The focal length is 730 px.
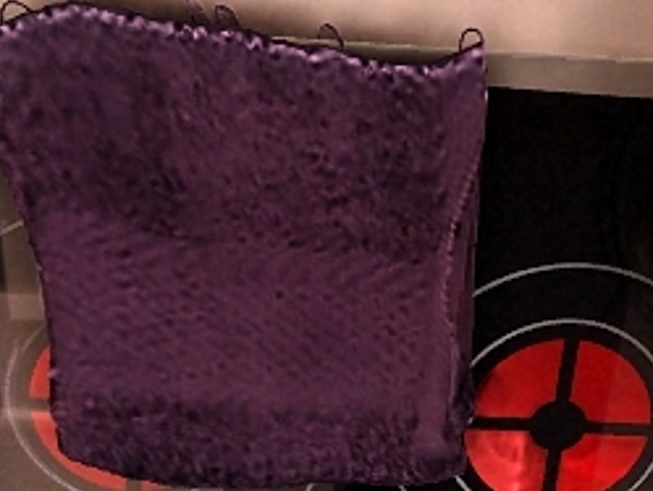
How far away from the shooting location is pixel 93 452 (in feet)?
0.591

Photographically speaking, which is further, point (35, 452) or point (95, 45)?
point (35, 452)

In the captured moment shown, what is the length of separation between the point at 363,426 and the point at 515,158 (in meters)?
0.073

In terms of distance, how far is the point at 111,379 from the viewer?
0.580 feet

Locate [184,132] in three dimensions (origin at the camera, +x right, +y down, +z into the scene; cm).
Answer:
(-3.0, -2.3, 15.9)

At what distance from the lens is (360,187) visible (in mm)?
161

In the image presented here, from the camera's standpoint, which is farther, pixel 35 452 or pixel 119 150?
pixel 35 452

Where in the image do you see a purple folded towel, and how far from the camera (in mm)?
(318,303), 169 mm

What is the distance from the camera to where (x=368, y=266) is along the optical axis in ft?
0.543

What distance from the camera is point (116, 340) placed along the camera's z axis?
17.4 centimetres

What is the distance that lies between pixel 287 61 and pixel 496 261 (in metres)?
0.069

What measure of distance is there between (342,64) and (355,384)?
7.3 cm

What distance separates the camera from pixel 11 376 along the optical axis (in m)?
0.187

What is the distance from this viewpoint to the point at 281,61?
6.11 inches

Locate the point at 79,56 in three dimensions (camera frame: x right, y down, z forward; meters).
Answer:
(-0.050, -0.038, 0.156)

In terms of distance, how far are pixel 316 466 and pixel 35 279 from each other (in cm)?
8.3

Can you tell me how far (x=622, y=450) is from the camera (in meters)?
0.190
